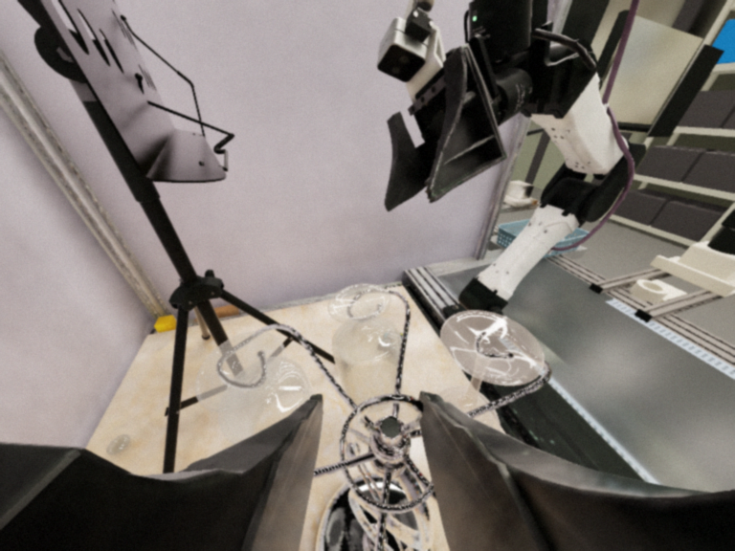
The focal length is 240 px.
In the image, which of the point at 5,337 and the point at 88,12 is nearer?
the point at 88,12

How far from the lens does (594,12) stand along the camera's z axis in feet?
2.518

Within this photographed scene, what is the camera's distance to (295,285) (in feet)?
2.479

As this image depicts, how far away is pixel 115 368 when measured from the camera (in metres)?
0.520

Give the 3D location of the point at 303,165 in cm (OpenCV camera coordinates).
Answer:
(-15.1, -25.9, 57.4)

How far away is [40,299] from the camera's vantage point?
0.396 metres

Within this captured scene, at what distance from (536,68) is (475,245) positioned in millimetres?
658

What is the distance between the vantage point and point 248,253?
65.5 centimetres

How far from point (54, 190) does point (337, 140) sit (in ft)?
1.790

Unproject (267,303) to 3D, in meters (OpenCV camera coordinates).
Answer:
(-0.315, 0.089, 0.764)

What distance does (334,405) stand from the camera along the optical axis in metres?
0.473

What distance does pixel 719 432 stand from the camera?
1.402ft

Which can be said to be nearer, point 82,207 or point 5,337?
point 5,337

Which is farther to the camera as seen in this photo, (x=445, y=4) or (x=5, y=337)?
(x=445, y=4)

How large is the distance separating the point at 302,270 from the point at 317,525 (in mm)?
552

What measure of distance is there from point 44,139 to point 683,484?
1169 millimetres

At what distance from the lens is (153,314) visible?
638 millimetres
